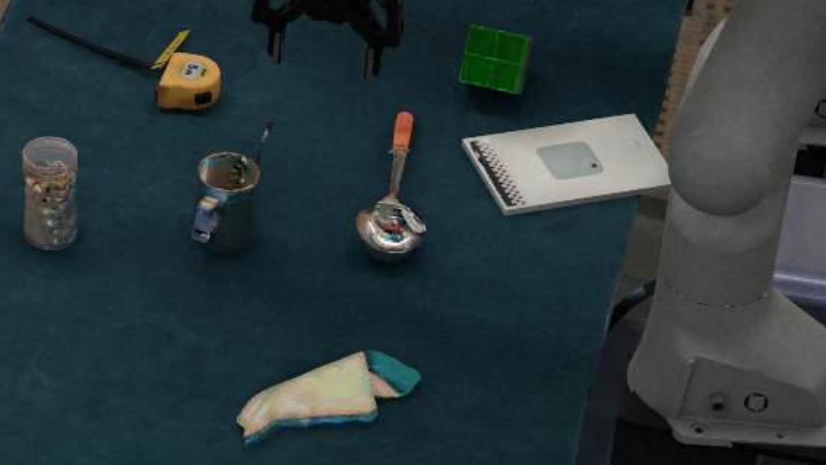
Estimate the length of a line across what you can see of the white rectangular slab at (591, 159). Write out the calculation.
True span ≈ 19.7 cm
Edge pixels: (480, 177), (657, 150)
Span in the image = √((657 − 480)² + (177 − 150)²) = 179 px
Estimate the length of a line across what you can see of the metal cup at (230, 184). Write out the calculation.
True span ≈ 6.4 cm
Edge pixels: (197, 180), (260, 188)
Span in the image = √((260 − 197)² + (188 − 180)²) = 64 px
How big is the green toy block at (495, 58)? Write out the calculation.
True span ≈ 6.5 cm
Edge pixels: (464, 52), (524, 65)
Span in the image = √((524 − 464)² + (65 − 52)²) = 61 px
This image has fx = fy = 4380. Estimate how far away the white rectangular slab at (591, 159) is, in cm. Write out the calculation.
Distance from the camera = focal length × true span ÷ span in the image = 4380 × 19.7 ÷ 179 = 482.0 cm
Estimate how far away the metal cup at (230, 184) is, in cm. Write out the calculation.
Distance from the camera = focal length × true span ÷ span in the image = 4380 × 6.4 ÷ 64 = 438.0 cm
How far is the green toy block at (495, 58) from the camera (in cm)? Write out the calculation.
Distance from the camera = focal length × true span ÷ span in the image = 4380 × 6.5 ÷ 61 = 466.7 cm
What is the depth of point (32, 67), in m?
4.65
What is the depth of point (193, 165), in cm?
452.6
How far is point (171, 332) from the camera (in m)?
4.30
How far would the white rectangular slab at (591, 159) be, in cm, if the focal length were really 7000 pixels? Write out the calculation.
Distance from the camera = focal length × true span ÷ span in the image = 7000 × 19.7 ÷ 179 = 770.4 cm
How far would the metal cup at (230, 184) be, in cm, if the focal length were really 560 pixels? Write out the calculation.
Distance from the camera = focal length × true span ÷ span in the image = 560 × 6.4 ÷ 64 = 56.0 cm
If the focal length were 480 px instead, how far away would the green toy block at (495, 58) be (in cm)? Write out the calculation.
Distance from the camera = focal length × true span ÷ span in the image = 480 × 6.5 ÷ 61 = 51.1 cm
